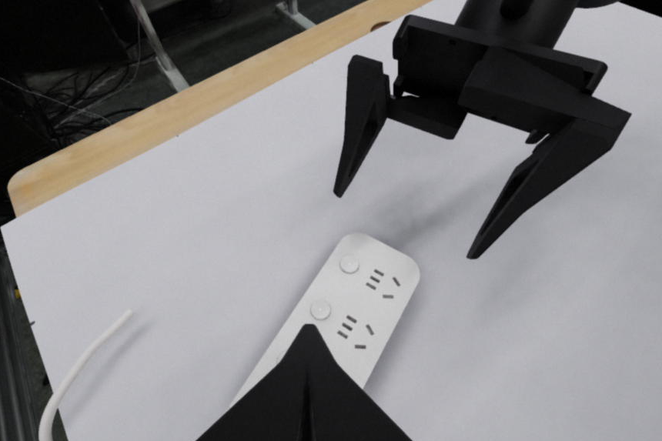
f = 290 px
**Question:** Required end-effector translation to the point at (611, 436)? Use a full sentence.
**Answer:** For the jaws to reach the point at (611, 436), they need to travel 201 mm to the right, 114 mm down and 39 mm forward.

**Question:** The point at (466, 11) is on the left or the right of the end effector? Use a full sentence.
**Answer:** Relative to the end effector, the point at (466, 11) falls on the right.

**Question:** In a straight line, how far is the point at (83, 431) from the fingertips? Use a full sentence.
**Answer:** The gap between the jaw tips and the point at (83, 431) is about 213 mm.

**Question:** The point at (466, 11) — how far ahead of the fingertips along the approach axis? Use a full sentence.
**Answer:** The fingertips would draw even with the point at (466, 11) after a forward move of 120 mm.

**Question:** How much up or down, in gripper terms, separates the jaws' aim from the point at (466, 11)? Use a full sentence.
**Answer:** Viewed through the wrist-mounted camera, the point at (466, 11) is displaced vertically from the gripper's boresight by 132 mm up.

